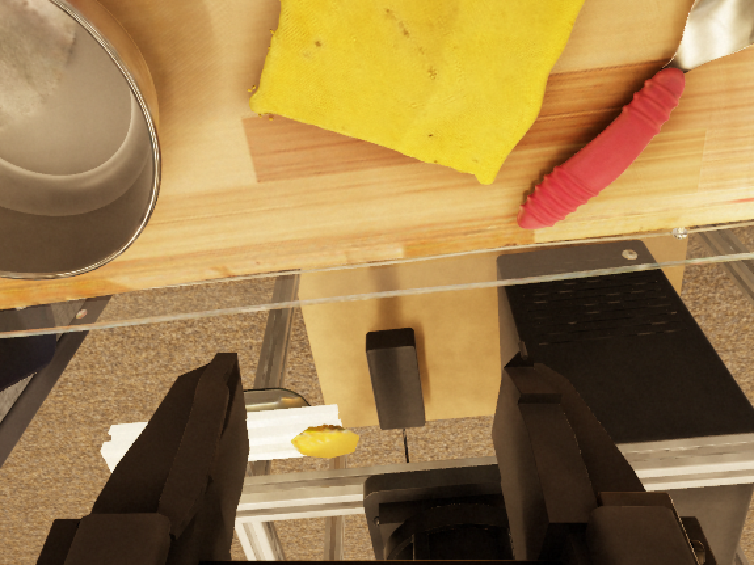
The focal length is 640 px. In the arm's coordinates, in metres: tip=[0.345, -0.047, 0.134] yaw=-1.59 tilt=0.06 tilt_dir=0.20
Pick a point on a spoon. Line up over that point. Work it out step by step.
Spoon: at (714, 12)
Where the gripper would land: (371, 118)
Gap right in the picture ≈ 0.122 m
Gap up in the picture ≈ 0.037 m
Picture right, in the arm's axes = (cos(yaw), sin(yaw)) = (cos(-1.59), sin(-1.59)) = (-0.019, -1.000)
Picture up, in the arm's axes = (-sin(yaw), cos(yaw)) = (1.000, -0.019)
Move = gap right * picture right + gap up * picture up = 0.122 * (-0.019, -1.000) + 0.037 * (1.000, -0.019) = (0.035, -0.123) m
Target = tip + move = (0.345, -0.047) + (0.035, -0.123) = (0.380, -0.170) m
Length of the move = sqrt(0.035^2 + (-0.123)^2) = 0.128 m
Lined up before moving (within 0.02 m)? 0.128 >= 0.02, so no
